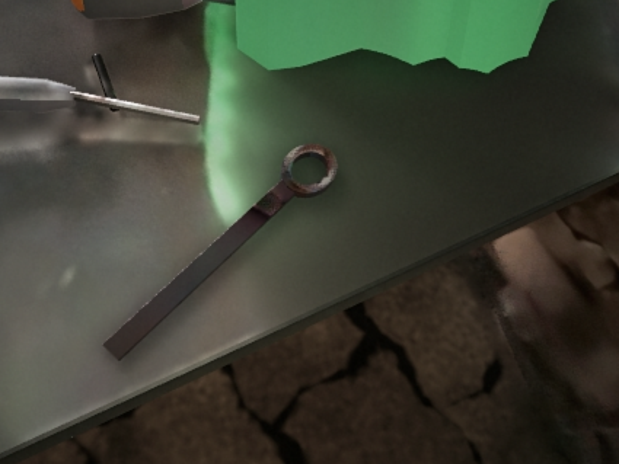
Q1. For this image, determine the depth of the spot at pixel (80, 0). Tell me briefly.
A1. 0.335 meters or so.

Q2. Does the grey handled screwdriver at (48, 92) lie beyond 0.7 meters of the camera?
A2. no

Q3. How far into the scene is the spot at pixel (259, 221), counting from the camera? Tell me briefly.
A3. About 0.314 meters.

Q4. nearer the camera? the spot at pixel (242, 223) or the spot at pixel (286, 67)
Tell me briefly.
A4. I'd say the spot at pixel (242, 223).

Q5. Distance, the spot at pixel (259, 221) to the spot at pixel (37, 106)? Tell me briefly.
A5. It's about 0.146 meters.

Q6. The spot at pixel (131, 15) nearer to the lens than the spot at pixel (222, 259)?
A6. no

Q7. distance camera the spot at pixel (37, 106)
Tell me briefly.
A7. Roughly 0.319 meters from the viewpoint.

